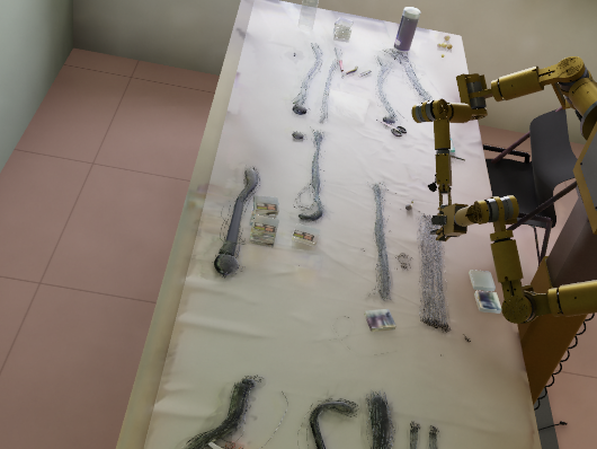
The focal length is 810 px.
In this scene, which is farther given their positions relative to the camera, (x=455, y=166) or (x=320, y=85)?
(x=320, y=85)

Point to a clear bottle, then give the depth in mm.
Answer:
(306, 2), 3457 mm

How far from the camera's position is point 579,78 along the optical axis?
259.1 centimetres

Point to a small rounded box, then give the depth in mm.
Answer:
(486, 298), 2423 mm

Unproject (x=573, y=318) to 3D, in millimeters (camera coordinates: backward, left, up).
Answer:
(-2600, -885, -302)

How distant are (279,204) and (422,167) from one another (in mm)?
608

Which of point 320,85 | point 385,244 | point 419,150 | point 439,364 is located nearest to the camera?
point 439,364

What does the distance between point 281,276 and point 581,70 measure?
116.4 centimetres

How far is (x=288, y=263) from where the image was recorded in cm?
240.8

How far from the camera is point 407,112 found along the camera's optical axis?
10.438 ft

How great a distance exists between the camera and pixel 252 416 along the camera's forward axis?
6.476 ft

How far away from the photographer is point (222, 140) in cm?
282.0

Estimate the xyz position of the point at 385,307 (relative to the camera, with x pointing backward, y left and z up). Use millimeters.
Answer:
(-2340, -252, -239)

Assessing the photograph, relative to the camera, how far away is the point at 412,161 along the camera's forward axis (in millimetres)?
2927

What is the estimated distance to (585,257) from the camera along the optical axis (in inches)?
96.21

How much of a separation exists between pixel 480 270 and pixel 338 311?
1.738 feet

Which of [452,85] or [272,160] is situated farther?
[452,85]

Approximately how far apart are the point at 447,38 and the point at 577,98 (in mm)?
1260

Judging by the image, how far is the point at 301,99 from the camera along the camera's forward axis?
10.211 feet
